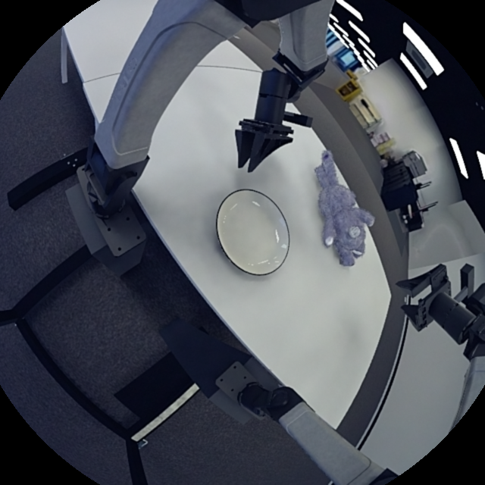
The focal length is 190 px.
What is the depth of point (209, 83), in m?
0.468
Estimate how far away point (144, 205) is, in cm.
30.8
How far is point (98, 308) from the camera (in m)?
0.755
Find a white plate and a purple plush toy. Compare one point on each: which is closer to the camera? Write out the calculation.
White plate: pixel (252, 248), depth ≈ 40.1 cm
Purple plush toy: pixel (335, 201), depth ≈ 51.1 cm
Comparison: 40.1 < 51.1
Closer to the camera: white plate
